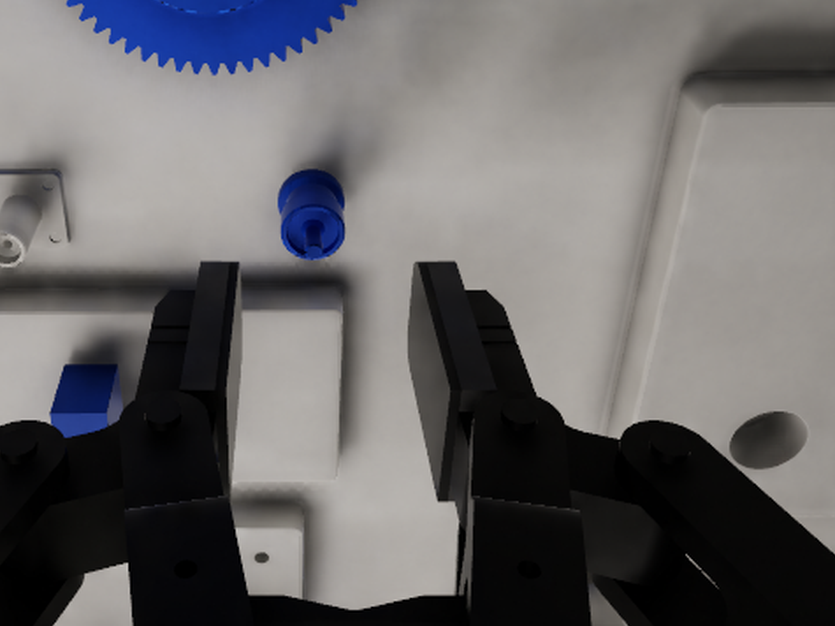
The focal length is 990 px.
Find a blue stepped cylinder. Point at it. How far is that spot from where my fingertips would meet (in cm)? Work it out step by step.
Where the fingertips would meet: pixel (327, 325), depth ≈ 17.2 cm
Blue stepped cylinder: pixel (308, 220), depth ≈ 19.2 cm
Forward = object depth - fingertip depth = 19.2 - 17.2 = 2.0 cm
Right of the fingertips ≈ -0.3 cm
Down from the fingertips ≈ -1.9 cm
Total distance = √(forward² + right² + down²) = √(2.0² + (-0.3)² + (-1.9)²) = 2.8 cm
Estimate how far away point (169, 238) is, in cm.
21.0
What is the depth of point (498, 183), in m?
0.203
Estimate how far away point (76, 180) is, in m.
0.203
